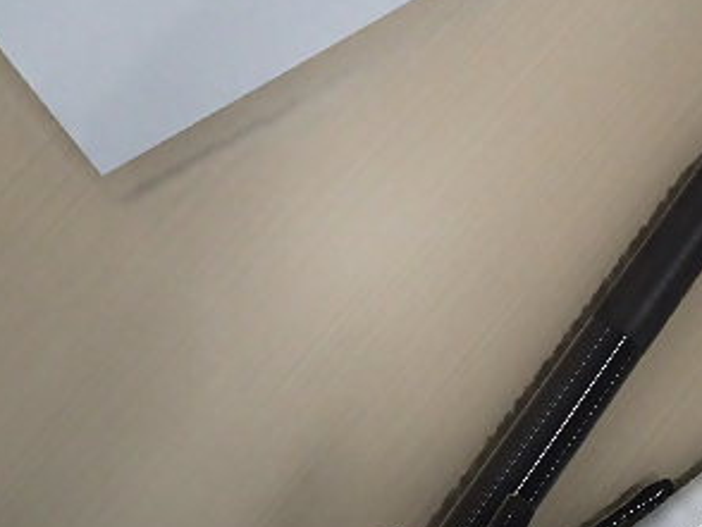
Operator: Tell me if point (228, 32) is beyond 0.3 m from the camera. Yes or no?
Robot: no
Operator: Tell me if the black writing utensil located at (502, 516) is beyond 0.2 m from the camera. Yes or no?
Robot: no
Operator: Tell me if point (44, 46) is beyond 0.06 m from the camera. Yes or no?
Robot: yes
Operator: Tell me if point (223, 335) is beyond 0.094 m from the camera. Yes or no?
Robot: yes
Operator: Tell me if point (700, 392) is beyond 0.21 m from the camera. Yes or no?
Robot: no
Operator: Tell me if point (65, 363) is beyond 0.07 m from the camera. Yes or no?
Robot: yes
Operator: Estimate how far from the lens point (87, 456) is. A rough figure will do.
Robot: ~0.13 m
